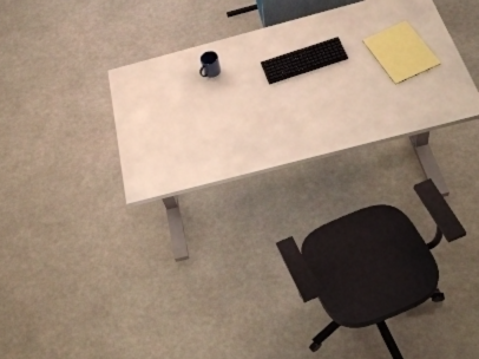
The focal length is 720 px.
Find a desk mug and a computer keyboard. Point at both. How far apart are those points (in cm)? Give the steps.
Desk mug: pixel (209, 67), depth ≈ 317.9 cm
Computer keyboard: pixel (309, 54), depth ≈ 316.6 cm
Offset in the image plane ≈ 44.3 cm
Depth offset = 317.9 - 316.6 = 1.3 cm
Straight-line distance = √(offset in the image plane² + depth offset²) = √(44.3² + 1.3²) = 44.3 cm
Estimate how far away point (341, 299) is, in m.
2.847
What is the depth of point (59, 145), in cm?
416.3
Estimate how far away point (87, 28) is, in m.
4.597
